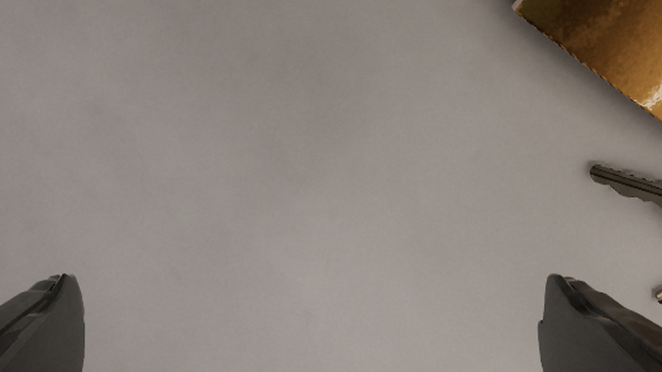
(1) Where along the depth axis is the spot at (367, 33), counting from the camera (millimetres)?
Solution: 213 mm
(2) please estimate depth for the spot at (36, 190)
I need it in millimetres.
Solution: 239 mm
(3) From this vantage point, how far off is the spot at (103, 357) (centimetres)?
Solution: 25.1 cm
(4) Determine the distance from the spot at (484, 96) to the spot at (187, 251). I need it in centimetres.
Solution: 8.8 cm
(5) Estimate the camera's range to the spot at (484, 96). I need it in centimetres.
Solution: 21.4 cm
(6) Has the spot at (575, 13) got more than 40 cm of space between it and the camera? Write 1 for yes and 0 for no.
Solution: 0
